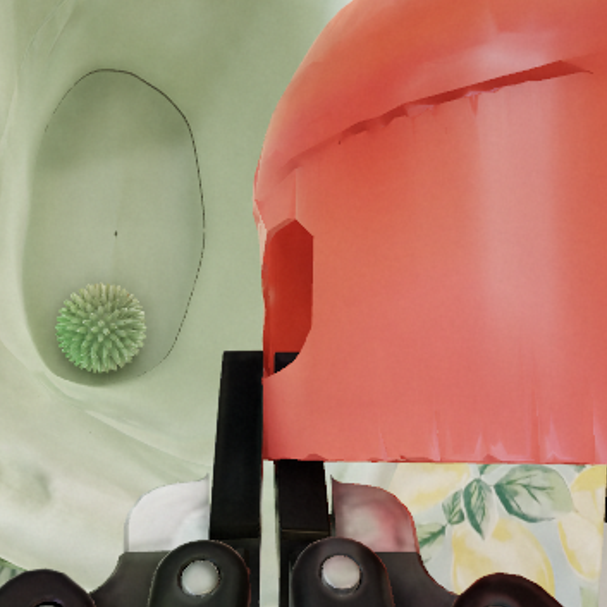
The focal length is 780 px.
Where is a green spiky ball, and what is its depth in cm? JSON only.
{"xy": [86, 322], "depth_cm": 36.7}
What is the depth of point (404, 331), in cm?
9.0
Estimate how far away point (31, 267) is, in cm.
39.4
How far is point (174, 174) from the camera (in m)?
0.439
